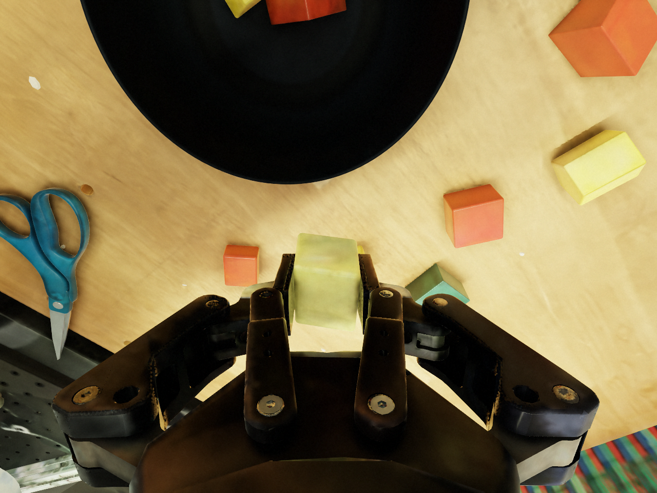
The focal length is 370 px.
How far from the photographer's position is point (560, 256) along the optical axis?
1.096ft

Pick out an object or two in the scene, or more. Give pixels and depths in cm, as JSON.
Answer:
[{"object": "pale yellow block", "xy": [317, 263], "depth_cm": 15.6}, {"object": "small red block", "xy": [235, 269], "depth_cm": 30.9}, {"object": "blue scissors", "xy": [42, 219], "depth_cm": 28.6}]

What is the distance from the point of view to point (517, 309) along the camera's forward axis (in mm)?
371

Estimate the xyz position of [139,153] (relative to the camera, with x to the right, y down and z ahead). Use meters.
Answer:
(-0.138, -0.067, 0.269)

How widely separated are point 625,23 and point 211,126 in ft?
0.784

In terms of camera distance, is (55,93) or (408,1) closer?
(408,1)

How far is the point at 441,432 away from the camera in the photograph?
8.5 centimetres

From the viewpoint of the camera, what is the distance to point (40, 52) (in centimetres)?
23.0

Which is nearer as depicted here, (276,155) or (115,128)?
(276,155)

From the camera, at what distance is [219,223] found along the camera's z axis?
304mm

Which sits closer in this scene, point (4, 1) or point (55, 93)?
point (4, 1)

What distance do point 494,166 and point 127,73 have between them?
0.249 m

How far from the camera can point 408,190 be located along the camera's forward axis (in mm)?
292

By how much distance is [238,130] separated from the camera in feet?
0.763

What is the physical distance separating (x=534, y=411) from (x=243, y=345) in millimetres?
93

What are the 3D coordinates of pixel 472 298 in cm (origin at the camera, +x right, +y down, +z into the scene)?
(14.0, 5.1, 36.1)

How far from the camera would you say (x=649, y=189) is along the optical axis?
11.73 inches

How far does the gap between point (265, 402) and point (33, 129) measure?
0.927 feet
